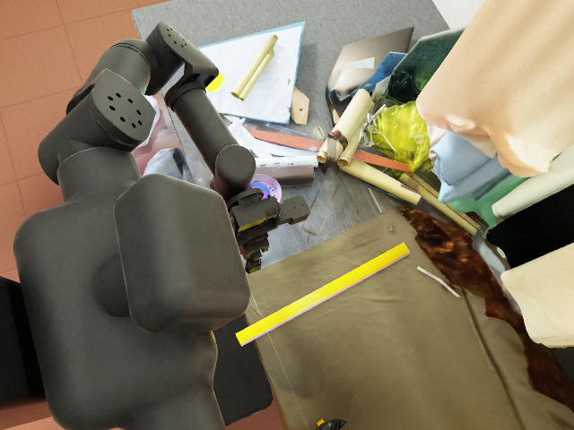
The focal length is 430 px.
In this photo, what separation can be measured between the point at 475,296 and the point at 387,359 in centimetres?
30.3

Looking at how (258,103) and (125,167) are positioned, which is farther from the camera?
(258,103)

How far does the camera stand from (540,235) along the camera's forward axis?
0.86m

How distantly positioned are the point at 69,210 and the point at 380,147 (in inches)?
37.87

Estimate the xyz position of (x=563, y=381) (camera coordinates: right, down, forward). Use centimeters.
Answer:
(70.6, 42.4, 109.8)

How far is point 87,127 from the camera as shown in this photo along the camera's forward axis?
1.742 ft

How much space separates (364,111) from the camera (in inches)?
48.16

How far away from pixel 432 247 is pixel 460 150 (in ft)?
1.14

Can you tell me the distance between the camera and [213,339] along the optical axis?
48.9 cm

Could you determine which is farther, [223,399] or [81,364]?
[223,399]

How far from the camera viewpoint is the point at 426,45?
1.21 metres

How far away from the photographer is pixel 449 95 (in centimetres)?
82.0

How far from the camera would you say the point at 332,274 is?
114.5cm

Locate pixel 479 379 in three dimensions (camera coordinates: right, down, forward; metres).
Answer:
(0.488, 0.417, 1.091)

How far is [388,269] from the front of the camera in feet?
3.82

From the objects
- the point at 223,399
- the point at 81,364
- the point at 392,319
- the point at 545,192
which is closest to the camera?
the point at 81,364

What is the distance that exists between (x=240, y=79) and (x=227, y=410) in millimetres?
1117
